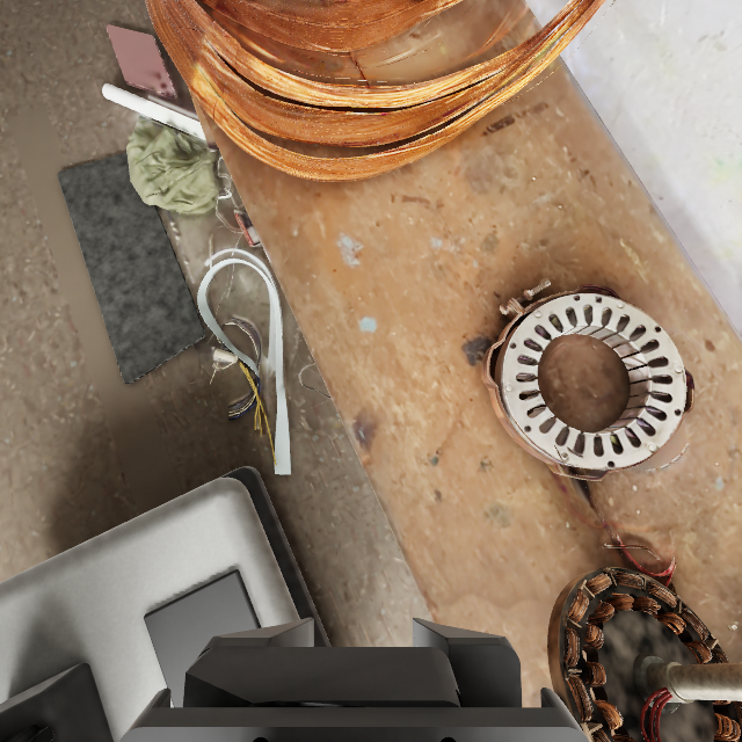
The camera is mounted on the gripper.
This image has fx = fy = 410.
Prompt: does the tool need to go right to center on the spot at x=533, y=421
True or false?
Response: True

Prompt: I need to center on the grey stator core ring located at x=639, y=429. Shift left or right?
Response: Right

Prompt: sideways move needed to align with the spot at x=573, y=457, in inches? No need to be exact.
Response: 6 in right

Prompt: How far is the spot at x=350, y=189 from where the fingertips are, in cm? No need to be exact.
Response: 35 cm

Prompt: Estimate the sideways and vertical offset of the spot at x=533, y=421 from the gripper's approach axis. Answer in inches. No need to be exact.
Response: 5 in right and 4 in up

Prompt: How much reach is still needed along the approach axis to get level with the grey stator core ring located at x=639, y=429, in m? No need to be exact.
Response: 0.11 m

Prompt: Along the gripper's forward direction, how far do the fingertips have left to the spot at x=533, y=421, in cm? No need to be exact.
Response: 12 cm

